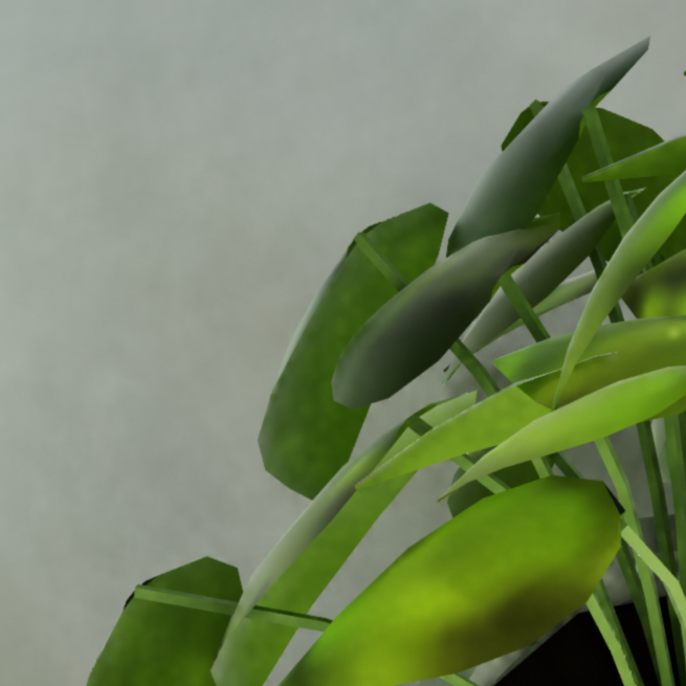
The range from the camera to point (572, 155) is 44.4 inches.
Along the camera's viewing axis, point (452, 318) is 37.7 inches out.
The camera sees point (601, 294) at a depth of 34.6 inches.
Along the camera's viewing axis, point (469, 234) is 39.6 inches out.
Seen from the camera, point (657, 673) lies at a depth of 40.5 inches.
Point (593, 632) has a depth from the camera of 41.4 inches.
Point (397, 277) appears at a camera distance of 39.8 inches.
